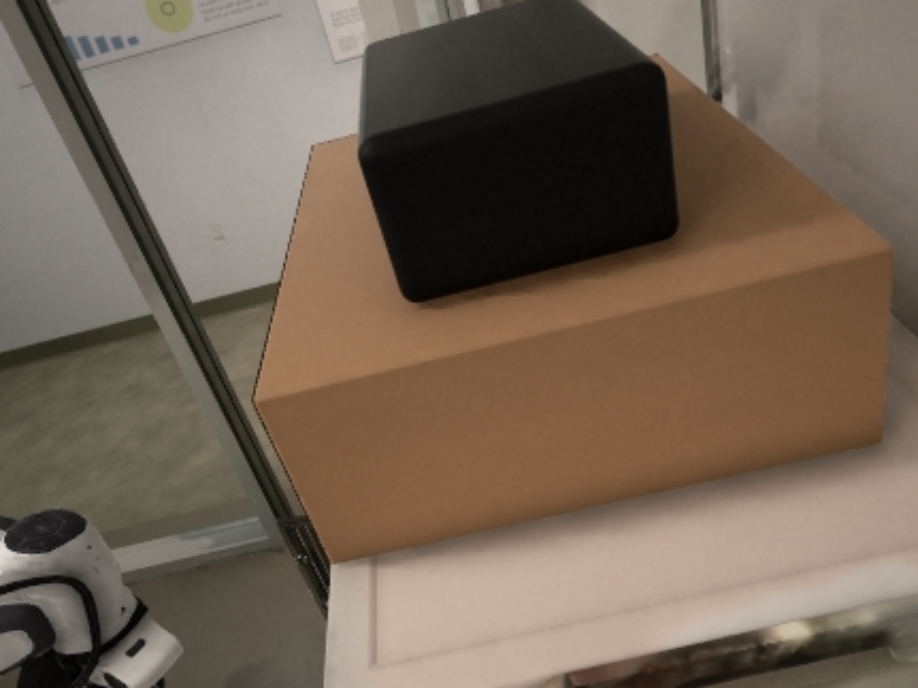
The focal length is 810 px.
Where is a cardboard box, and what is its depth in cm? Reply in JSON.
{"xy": [701, 312], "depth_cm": 30.7}
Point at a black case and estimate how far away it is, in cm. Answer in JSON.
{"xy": [533, 116], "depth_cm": 30.3}
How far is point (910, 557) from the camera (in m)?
0.299
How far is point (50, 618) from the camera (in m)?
0.775
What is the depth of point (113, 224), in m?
2.012
